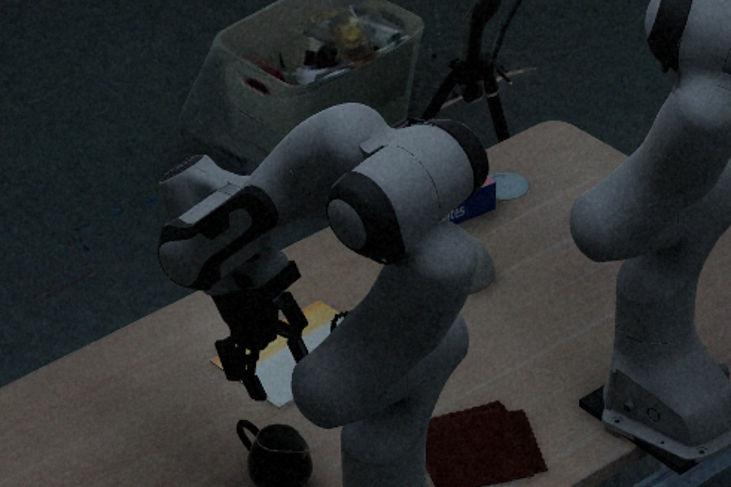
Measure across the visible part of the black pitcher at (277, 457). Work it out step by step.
True span ≈ 8.7 cm
Edges: (247, 457), (310, 457)
Apparent span = 310 - 247 = 63 px
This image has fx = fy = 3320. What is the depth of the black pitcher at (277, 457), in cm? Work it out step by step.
Depth = focal length × true span / apparent span = 3320 × 8.7 / 63 = 458.5 cm
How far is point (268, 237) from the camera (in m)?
4.32
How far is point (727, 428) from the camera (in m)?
4.62
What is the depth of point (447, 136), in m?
4.00
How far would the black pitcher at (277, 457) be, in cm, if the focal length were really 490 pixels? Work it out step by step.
Depth = focal length × true span / apparent span = 490 × 8.7 / 63 = 67.7 cm
